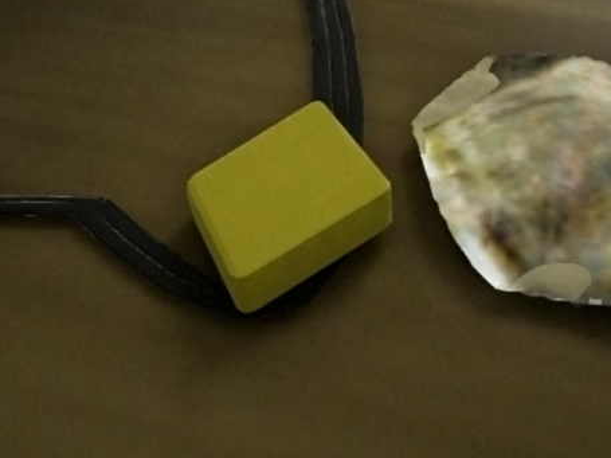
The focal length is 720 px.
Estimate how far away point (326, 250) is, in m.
0.13
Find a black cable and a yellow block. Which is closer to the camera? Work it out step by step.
Black cable: at (353, 125), depth ≈ 16.7 cm
Yellow block: at (313, 165), depth ≈ 14.2 cm
Compare the depths: 14.2 < 16.7
Closer: yellow block
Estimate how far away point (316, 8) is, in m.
0.21
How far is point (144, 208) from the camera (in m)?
0.15
